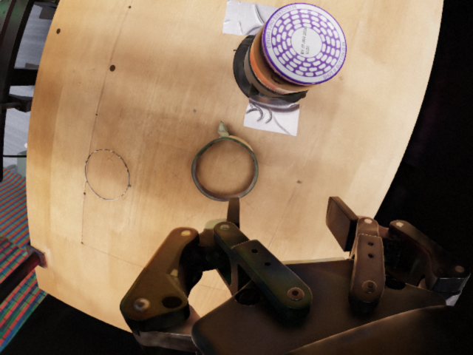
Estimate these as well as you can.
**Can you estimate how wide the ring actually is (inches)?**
Something like 3.2 inches.

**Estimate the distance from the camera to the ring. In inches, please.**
11.7 inches, roughly.

